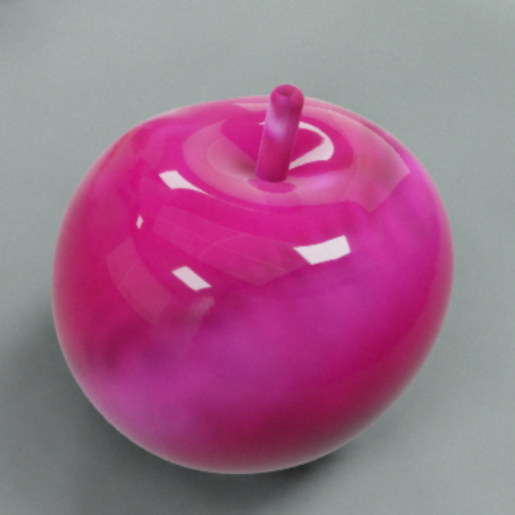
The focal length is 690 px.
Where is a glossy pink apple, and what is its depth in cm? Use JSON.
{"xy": [252, 253], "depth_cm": 10.8}
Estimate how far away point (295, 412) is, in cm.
11.3
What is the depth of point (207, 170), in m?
0.121
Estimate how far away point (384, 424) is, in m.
0.168
